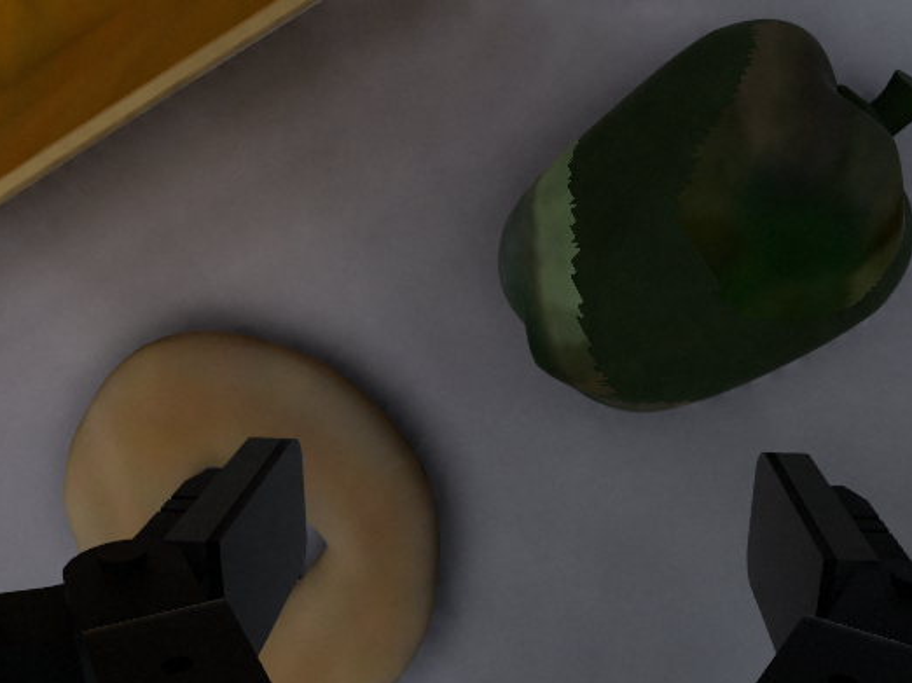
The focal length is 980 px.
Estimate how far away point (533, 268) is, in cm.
19.0
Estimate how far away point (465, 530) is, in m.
0.260
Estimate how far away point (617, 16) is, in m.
0.213
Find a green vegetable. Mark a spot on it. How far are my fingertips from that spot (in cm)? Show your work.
Where the fingertips would meet: pixel (528, 501), depth ≈ 15.3 cm
Green vegetable: pixel (633, 219), depth ≈ 17.7 cm
Forward = object depth − fingertip depth = 17.7 − 15.3 = 2.4 cm
Right of the fingertips ≈ 1.8 cm
Down from the fingertips ≈ -4.9 cm
Straight-line distance = √(forward² + right² + down²) = √(2.4² + 1.8² + (-4.9)²) = 5.7 cm
